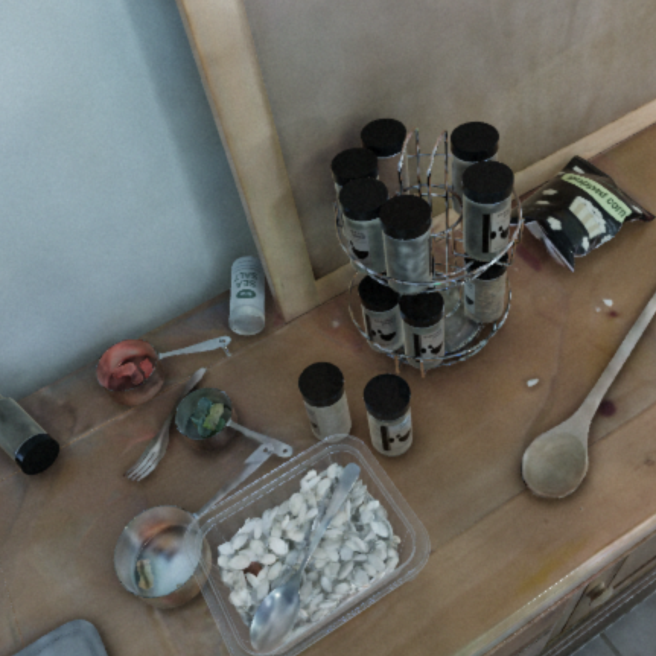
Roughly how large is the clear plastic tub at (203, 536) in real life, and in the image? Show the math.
Physical span ≈ 18.5 cm
Opposite edges: (211, 611), (395, 487)
Apparent span = √((395 - 211)² + (611 - 487)²) = 222 px
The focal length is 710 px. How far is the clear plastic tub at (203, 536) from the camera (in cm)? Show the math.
Distance from the camera = focal length × physical span / apparent span = 710 × 18.5 / 222 = 59.2 cm
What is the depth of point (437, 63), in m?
0.718
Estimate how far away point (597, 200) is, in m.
0.839
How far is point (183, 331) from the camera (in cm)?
85.8
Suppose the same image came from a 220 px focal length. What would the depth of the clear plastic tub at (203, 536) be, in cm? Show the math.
Distance from the camera = focal length × physical span / apparent span = 220 × 18.5 / 222 = 18.3 cm
